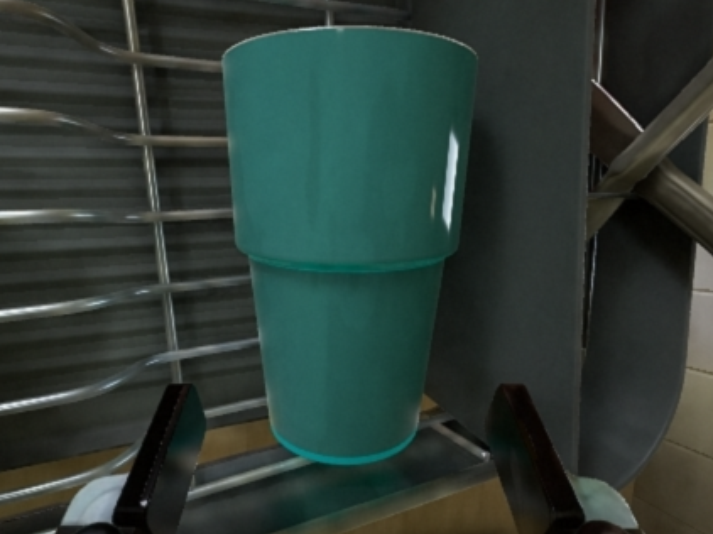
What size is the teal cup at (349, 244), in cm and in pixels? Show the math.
Real span ≈ 13.8 cm
Edges: (349, 25), (349, 464)
Span in pixels = 464 − 25 = 439 px
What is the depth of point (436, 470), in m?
0.176
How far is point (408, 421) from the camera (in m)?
0.157
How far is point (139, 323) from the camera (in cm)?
19.3
